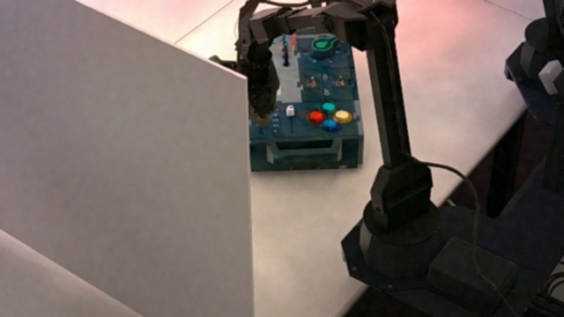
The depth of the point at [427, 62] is 8.2 ft.
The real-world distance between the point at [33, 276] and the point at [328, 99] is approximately 2.1 ft.
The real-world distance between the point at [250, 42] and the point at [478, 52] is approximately 2.2 ft.
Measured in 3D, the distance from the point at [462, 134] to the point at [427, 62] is 0.8 ft.
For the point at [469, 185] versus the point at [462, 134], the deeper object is the point at [462, 134].
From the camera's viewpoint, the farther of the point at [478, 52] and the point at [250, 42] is the point at [478, 52].
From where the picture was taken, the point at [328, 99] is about 7.5 ft away.
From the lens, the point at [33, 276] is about 6.8 ft away.
